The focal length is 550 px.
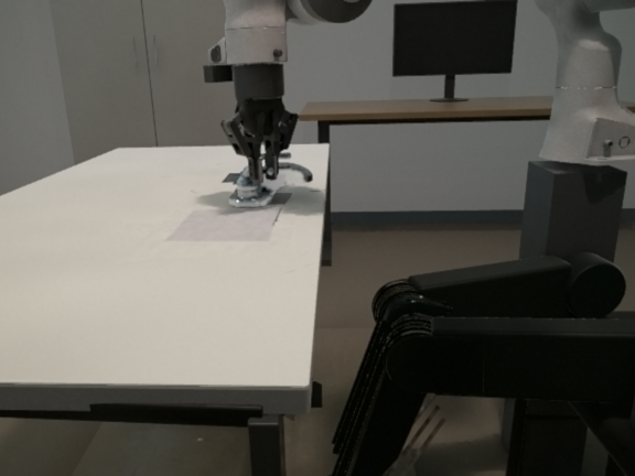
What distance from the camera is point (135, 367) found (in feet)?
1.387

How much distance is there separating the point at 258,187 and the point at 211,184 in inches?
7.04

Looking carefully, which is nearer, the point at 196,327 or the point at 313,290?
the point at 196,327

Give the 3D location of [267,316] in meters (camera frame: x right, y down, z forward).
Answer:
(-0.046, 0.073, 0.504)

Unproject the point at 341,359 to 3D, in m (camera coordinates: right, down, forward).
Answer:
(0.078, 0.406, 1.837)

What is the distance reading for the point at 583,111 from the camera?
1074 millimetres

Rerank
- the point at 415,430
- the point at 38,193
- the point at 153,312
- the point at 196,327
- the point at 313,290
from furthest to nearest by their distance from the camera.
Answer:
the point at 415,430, the point at 38,193, the point at 313,290, the point at 153,312, the point at 196,327

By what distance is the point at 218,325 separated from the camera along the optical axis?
489mm

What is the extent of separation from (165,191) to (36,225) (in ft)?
0.837

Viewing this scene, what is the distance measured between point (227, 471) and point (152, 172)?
29.32 inches

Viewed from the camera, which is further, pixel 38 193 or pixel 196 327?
pixel 38 193

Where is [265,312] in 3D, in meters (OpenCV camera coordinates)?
(-0.049, 0.070, 0.513)

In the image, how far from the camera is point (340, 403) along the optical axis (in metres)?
1.602

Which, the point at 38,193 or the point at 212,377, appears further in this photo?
the point at 38,193

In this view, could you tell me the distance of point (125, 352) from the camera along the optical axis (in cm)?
44.6

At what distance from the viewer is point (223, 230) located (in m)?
0.764

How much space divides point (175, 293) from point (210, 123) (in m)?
2.285

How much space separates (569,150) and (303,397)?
90.7cm

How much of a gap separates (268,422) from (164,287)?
234mm

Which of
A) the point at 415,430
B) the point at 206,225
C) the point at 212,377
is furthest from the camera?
the point at 415,430

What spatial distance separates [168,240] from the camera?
725 mm

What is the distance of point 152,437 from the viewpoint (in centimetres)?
146.1

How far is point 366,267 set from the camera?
2652mm
